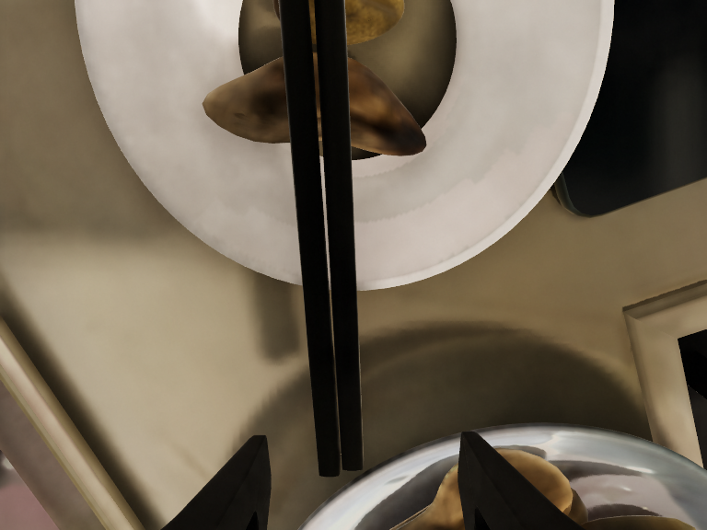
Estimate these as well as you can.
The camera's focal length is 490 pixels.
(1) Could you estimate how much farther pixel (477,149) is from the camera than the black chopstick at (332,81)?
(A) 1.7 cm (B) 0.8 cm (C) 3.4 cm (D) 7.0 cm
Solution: (C) 3.4 cm
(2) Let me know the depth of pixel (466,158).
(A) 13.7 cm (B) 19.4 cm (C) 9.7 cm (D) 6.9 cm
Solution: (A) 13.7 cm
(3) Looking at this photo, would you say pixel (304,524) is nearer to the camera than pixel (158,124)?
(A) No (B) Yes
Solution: (A) No
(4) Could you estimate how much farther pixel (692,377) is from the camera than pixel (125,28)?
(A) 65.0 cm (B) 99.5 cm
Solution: (A) 65.0 cm
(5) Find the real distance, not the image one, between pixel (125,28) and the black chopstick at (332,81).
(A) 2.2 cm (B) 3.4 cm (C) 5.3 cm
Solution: (C) 5.3 cm
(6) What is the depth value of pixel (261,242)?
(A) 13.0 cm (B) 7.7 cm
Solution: (A) 13.0 cm
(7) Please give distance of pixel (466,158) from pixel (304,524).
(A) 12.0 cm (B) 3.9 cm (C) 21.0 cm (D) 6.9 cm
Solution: (A) 12.0 cm
